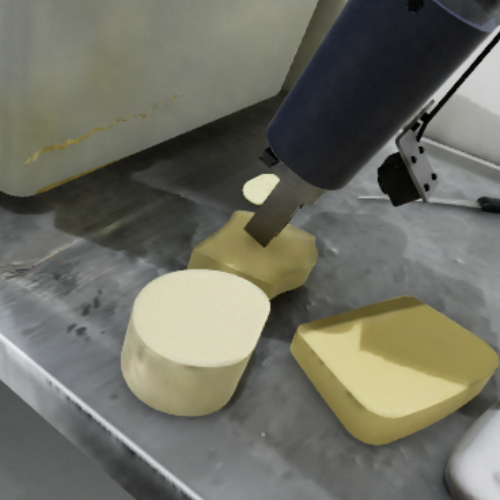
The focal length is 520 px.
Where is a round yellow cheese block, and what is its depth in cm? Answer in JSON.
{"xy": [199, 362], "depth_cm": 22.9}
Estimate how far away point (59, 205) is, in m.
0.385
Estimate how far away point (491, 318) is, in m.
0.346
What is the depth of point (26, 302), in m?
0.300
